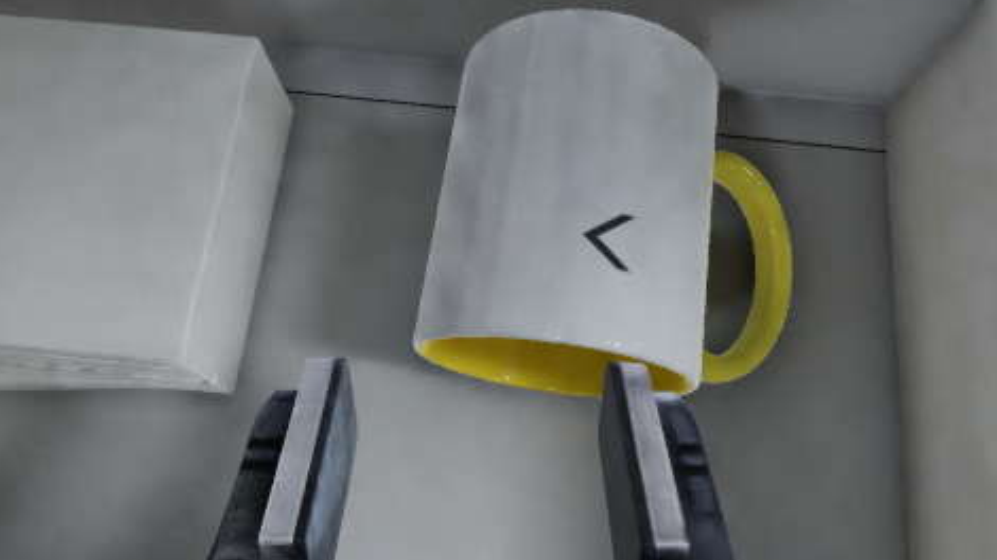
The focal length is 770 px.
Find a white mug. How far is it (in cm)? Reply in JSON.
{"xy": [575, 138], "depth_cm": 20.1}
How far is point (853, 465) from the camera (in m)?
0.253
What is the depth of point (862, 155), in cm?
29.0
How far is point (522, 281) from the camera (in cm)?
19.0
